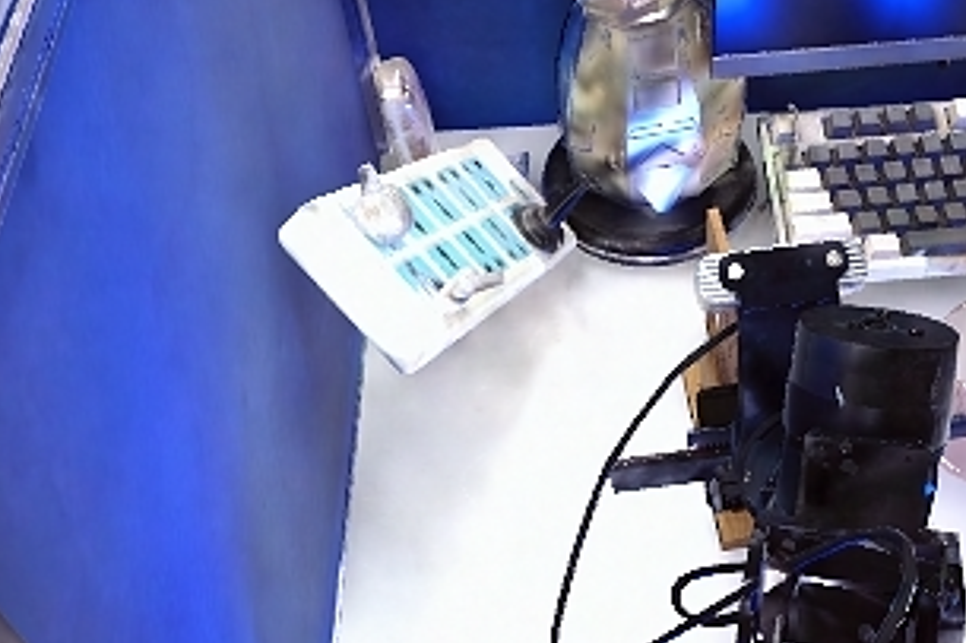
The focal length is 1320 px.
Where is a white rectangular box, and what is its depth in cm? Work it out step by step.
Position in the image: (441, 251)
Edge pixels: (397, 168), (500, 303)
Apparent size = √((500 − 397)² + (303 − 168)²) = 170 px
Actual size ≈ 9.8 cm
Depth = focal length × actual size / apparent size = 1320 × 9.8 / 170 = 76.1 cm
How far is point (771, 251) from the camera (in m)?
0.576
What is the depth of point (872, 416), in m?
0.470
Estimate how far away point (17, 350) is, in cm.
37.9
